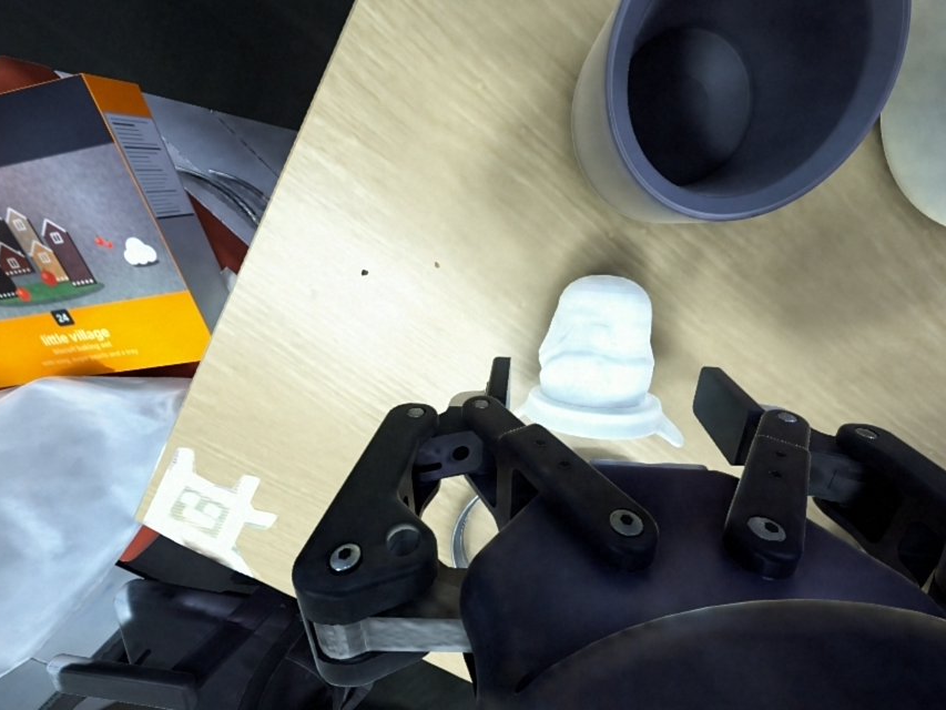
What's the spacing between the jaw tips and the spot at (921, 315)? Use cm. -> 20.1 cm
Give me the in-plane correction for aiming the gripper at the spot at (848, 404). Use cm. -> right by 16.9 cm / down by 4.9 cm
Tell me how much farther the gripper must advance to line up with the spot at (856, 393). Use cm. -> 6.5 cm
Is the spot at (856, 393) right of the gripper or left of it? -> right
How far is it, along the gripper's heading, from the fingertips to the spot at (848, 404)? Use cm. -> 6.5 cm
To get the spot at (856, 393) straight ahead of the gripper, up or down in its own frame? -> down
